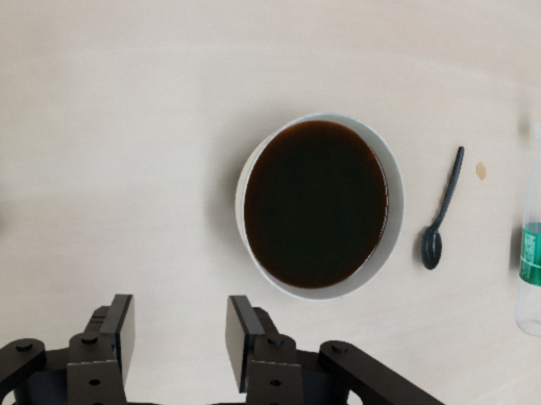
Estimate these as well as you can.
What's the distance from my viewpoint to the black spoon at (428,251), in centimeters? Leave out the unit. 35.1
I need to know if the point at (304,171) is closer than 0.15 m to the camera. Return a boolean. False
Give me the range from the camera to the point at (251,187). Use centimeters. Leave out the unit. 24.0
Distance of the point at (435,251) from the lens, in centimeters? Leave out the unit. 35.2
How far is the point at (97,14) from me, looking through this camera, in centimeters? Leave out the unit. 23.5
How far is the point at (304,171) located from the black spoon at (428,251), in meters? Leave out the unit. 0.169
